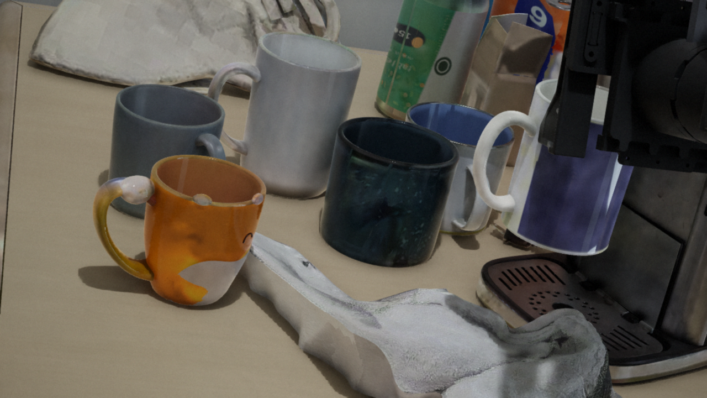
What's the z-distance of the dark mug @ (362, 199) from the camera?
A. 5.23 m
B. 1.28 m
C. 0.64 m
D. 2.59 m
B. 1.28 m

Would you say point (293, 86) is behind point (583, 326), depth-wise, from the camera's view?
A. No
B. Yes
B. Yes

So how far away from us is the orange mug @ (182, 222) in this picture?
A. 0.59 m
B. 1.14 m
B. 1.14 m

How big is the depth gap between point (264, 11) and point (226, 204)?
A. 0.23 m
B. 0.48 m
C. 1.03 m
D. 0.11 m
B. 0.48 m

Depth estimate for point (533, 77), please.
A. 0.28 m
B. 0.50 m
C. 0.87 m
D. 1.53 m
D. 1.53 m

